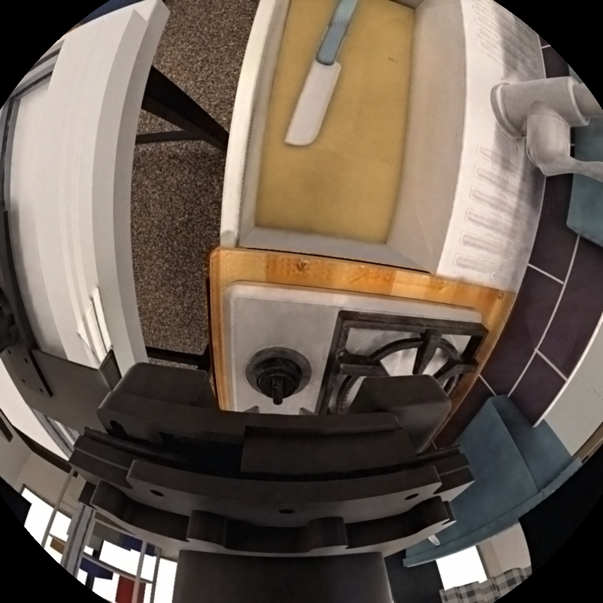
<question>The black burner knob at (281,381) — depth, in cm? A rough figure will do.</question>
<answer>16</answer>
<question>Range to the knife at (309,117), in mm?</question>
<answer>190</answer>
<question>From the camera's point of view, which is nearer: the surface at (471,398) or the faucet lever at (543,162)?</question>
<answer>faucet lever at (543,162)</answer>
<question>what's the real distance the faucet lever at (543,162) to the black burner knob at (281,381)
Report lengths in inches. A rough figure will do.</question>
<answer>9</answer>
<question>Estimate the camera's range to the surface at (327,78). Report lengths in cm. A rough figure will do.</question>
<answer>17</answer>
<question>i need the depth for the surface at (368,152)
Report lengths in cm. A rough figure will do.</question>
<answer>21</answer>
